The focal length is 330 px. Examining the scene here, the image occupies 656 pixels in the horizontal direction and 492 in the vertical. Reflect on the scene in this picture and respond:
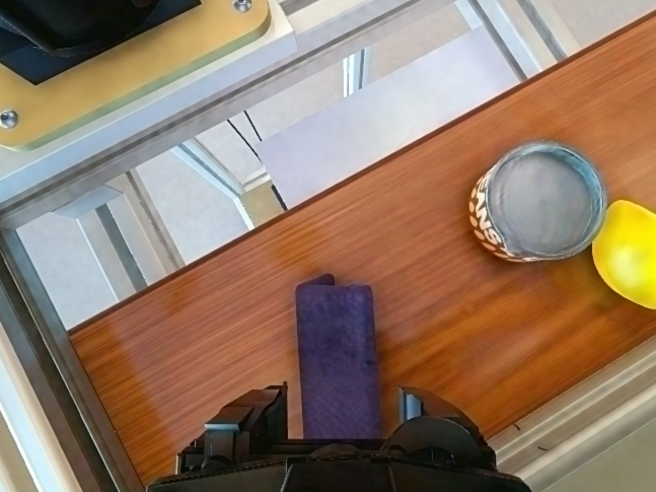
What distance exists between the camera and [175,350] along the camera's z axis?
20.7cm

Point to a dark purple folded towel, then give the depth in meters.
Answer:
[349,348], 0.166 meters

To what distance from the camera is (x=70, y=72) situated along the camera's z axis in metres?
0.17

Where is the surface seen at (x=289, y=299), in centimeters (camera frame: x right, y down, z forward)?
(-2.3, 3.4, 20.7)

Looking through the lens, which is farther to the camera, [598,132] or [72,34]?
[598,132]

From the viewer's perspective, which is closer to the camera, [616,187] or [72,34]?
[72,34]

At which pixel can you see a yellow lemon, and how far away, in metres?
[622, 250], 0.167 metres

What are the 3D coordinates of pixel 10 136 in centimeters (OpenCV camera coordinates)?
(-14.5, -5.0, 16.6)

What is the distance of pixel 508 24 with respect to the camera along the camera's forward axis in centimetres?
24.5

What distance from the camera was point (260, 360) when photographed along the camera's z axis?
0.20 meters

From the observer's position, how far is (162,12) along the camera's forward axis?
16.3 centimetres

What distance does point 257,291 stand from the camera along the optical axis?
20.9cm

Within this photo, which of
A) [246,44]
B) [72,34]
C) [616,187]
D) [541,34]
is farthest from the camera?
[541,34]

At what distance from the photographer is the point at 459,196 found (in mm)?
209

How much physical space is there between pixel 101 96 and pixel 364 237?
0.15 meters

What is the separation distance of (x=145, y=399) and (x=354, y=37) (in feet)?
0.83

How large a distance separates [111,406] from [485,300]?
0.23 meters

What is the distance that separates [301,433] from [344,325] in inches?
3.17

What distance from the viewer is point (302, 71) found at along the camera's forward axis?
0.704 ft
